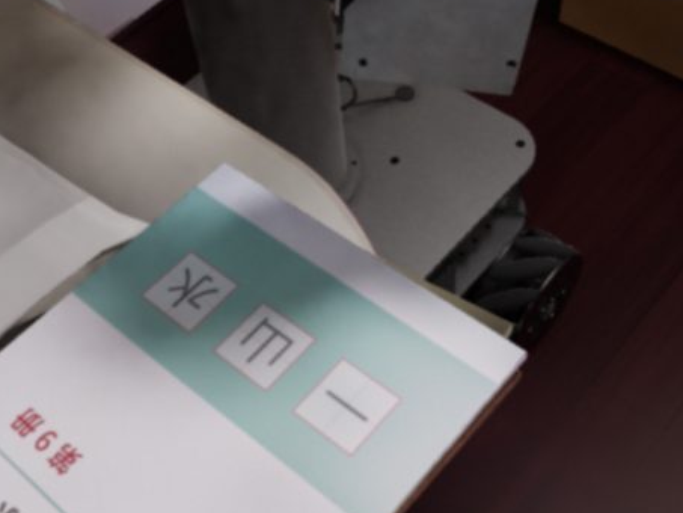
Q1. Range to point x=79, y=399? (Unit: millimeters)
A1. 464

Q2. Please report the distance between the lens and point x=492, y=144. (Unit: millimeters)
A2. 1277

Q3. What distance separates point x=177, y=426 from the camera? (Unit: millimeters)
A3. 451

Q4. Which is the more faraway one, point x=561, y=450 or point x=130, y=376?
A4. point x=561, y=450

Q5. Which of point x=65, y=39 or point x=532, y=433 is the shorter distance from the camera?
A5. point x=65, y=39

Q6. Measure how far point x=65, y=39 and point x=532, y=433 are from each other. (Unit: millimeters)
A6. 867

